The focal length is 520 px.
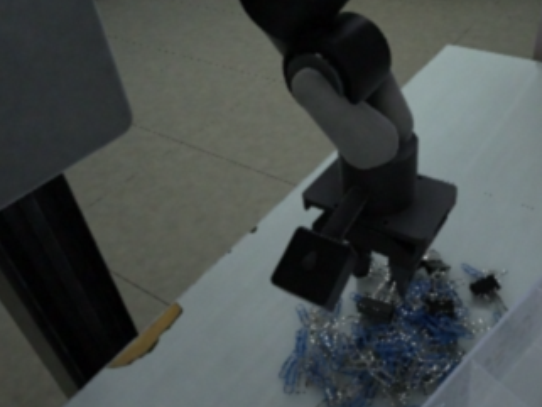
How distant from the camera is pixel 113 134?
1.600ft

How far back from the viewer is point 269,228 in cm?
58.8

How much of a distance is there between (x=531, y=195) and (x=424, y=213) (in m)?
0.280

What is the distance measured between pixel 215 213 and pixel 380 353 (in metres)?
1.386

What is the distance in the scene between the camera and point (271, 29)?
1.045 ft

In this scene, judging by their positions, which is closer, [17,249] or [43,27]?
[43,27]

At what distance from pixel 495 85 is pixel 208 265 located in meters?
1.064

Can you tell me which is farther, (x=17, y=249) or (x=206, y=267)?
(x=206, y=267)

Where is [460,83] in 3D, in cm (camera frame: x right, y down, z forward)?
(29.6, -18.7, 77.8)

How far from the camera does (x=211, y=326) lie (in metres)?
0.499

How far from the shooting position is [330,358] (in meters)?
0.444

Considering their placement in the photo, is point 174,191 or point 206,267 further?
point 174,191

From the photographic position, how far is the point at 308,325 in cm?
47.6

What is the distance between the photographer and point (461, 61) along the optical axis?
83.3 cm

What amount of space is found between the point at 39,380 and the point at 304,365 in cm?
115.3

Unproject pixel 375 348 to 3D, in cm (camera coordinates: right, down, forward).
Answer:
(8.9, 12.1, 44.0)

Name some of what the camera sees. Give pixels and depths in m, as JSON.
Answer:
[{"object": "black binder clip", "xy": [377, 309], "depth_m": 0.460}]

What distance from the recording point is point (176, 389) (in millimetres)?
457
